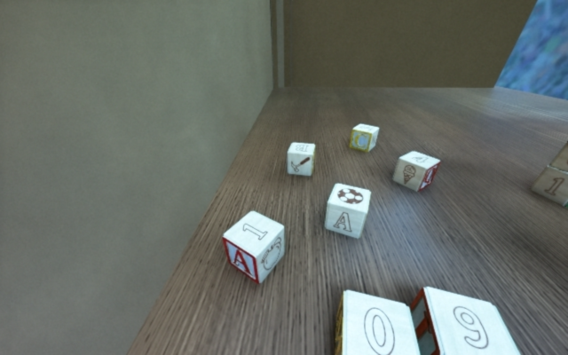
Q: For this image, determine the depth of the white cube at 343,220. Measure in inches.
A: approx. 6.4 in
Q: What's the range from the camera to the point at 85,291? Measure in inches.
A: approx. 3.3 in
Q: Tell me how far into the scene the point at 469,283 sits, measured from the camera. Measure in inches.
A: approx. 5.3 in
Q: what's the real distance the point at 108,170 to the white cube at 343,220
Measure in inches.
A: approx. 5.9 in
Q: quick q: the point at 554,258 under 3 in from the cam? Write 1 for yes and 0 for no.
A: 0
Q: Measure the straight-line distance from the point at 506,172 to the point at 99,138. Measure in inches.
A: approx. 15.1 in
Q: Calculate the distance from the point at 85,291 to the point at 469,283. Measure in inches.
A: approx. 8.3 in
Q: Determine whether the point at 108,170 is positioned at a distance of less than 8.4 in from the camera. Write 1 for yes and 0 for no.
A: 1
